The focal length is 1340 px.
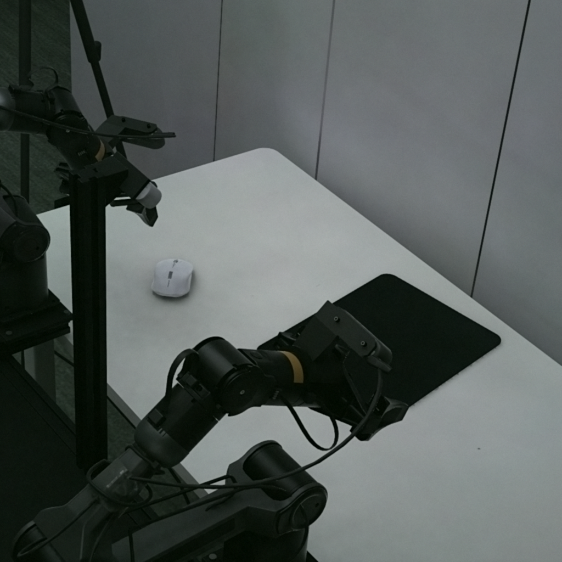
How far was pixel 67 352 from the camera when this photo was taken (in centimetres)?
314.3

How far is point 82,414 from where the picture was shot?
1686mm

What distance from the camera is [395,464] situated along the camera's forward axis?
181.3 cm

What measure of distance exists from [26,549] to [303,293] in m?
0.903

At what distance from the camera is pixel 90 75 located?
2.913 meters

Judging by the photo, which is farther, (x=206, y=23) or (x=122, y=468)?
(x=206, y=23)

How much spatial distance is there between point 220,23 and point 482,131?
2.553ft

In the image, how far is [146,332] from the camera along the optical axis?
201.2 cm

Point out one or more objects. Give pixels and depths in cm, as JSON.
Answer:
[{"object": "grey mouse", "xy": [172, 284], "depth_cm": 207.0}]

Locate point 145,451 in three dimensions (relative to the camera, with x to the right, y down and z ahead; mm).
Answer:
(-132, 167, 1307)

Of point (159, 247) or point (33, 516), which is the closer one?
point (33, 516)

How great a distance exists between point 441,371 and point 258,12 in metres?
0.873

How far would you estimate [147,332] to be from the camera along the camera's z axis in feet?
6.597

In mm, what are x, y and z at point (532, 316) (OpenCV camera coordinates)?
(398, 57, 2110)

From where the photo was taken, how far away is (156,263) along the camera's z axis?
216.1 cm

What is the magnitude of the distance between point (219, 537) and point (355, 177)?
1.039m

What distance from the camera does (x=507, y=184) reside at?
206.1 cm

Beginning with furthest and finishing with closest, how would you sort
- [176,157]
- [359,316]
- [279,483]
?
[176,157] > [359,316] > [279,483]
